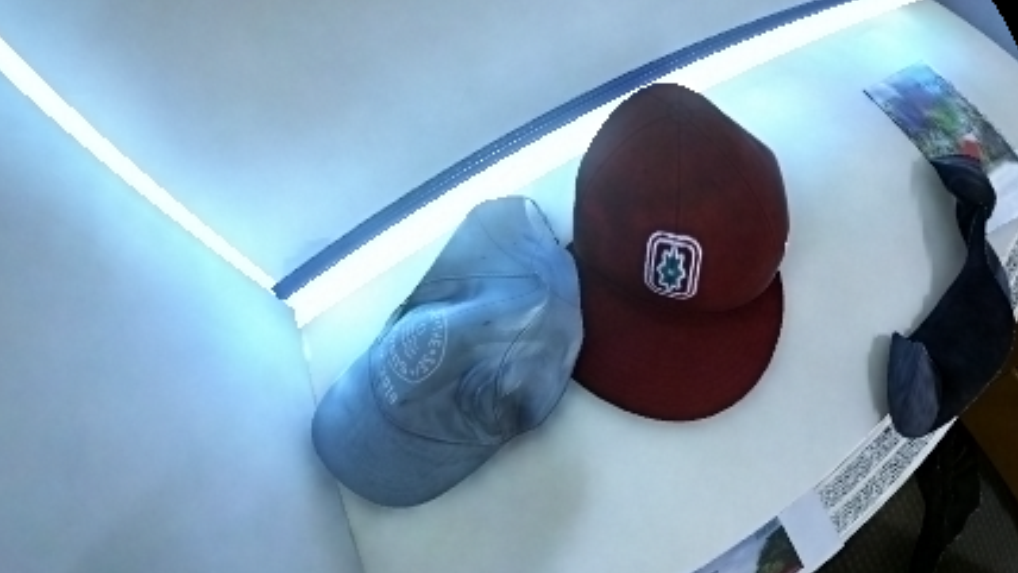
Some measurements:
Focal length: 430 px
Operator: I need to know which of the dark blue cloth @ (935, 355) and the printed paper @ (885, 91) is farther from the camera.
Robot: The printed paper
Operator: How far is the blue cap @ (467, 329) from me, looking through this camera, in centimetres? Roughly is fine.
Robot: 27 centimetres
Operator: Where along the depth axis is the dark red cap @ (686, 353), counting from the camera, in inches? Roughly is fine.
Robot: 11 inches
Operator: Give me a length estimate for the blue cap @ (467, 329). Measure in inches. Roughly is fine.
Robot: 10 inches
